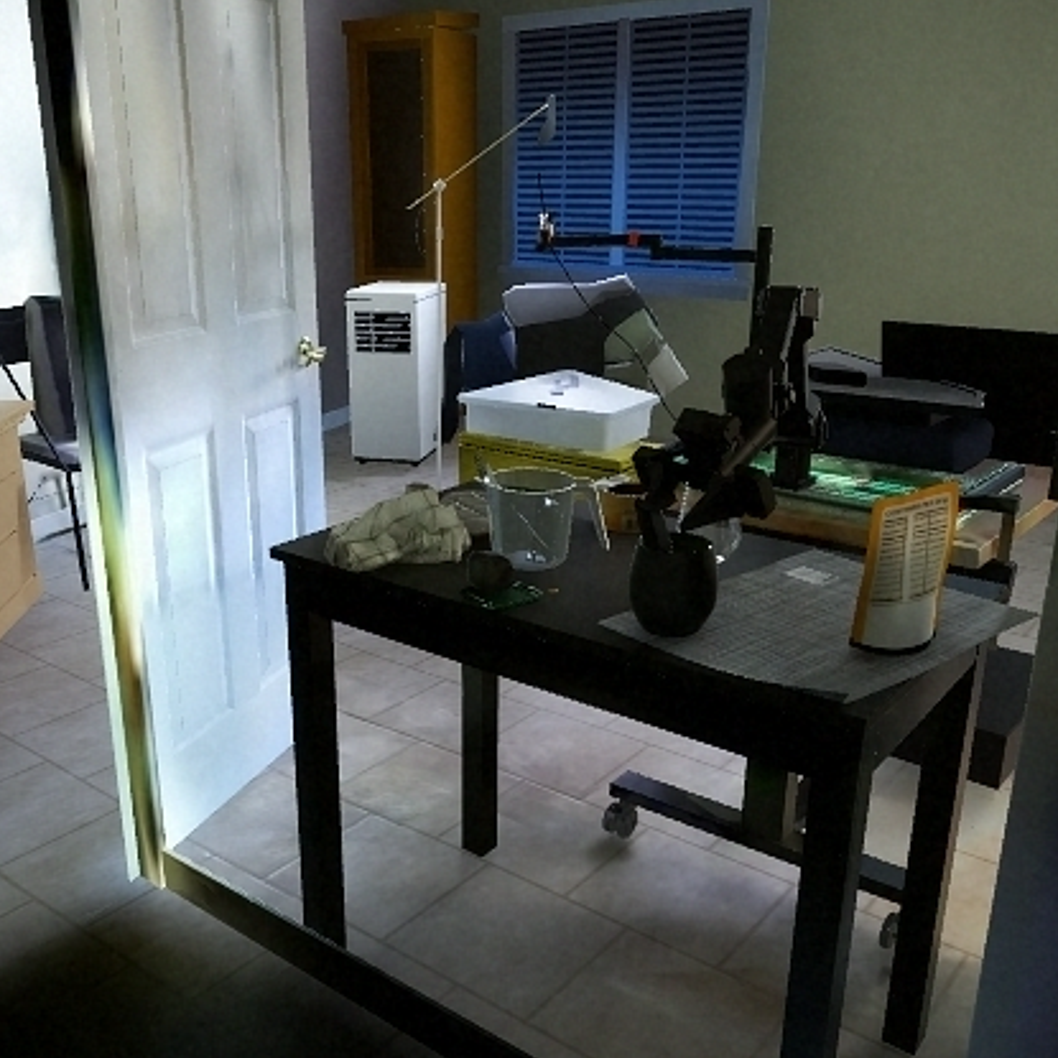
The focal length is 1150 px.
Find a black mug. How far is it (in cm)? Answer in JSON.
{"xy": [671, 600], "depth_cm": 132.6}
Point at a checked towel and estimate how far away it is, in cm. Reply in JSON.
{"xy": [434, 539], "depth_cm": 163.4}
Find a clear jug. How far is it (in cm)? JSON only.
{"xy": [526, 536], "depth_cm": 156.5}
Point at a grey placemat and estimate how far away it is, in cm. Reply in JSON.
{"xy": [796, 605], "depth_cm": 146.1}
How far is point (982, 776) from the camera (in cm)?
231.0
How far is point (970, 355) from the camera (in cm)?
213.8
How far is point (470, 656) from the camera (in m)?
1.52
